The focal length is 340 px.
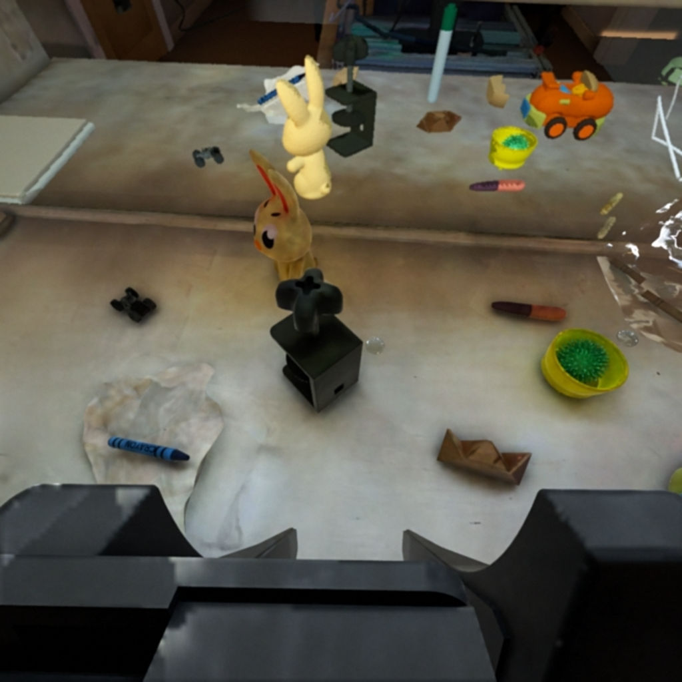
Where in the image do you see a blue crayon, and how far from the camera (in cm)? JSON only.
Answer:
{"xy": [150, 451], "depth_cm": 23.1}

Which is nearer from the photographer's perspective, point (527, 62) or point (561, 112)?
point (527, 62)

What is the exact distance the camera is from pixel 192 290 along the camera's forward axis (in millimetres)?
362

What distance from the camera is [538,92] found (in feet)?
0.893

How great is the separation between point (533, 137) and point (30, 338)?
503 mm

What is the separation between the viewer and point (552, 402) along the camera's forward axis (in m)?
0.299

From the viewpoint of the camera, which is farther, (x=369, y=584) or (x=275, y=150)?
(x=275, y=150)

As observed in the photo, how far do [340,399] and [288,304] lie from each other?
0.119m

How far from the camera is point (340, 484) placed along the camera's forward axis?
26.3cm

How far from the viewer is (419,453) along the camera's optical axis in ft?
0.904

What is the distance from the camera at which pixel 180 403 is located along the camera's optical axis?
0.841 ft

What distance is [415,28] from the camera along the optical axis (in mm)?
246

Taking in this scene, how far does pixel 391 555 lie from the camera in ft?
0.784

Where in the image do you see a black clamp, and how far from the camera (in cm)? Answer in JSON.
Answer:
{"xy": [333, 368], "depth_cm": 24.3}

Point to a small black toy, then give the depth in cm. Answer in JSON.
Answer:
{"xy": [139, 309], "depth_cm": 33.4}

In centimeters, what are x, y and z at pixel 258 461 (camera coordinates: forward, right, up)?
(27.1, -6.5, -9.6)

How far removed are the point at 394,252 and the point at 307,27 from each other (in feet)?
0.693

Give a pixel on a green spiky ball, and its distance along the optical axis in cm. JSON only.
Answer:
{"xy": [583, 361], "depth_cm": 28.7}

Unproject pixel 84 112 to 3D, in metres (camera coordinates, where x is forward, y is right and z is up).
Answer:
(0.315, -0.237, 0.211)

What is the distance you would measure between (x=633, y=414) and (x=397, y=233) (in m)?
0.285

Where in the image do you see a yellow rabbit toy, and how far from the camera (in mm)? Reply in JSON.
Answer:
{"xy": [274, 228], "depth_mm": 280}

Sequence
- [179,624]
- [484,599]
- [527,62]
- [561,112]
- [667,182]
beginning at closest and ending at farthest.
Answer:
[179,624]
[484,599]
[527,62]
[561,112]
[667,182]
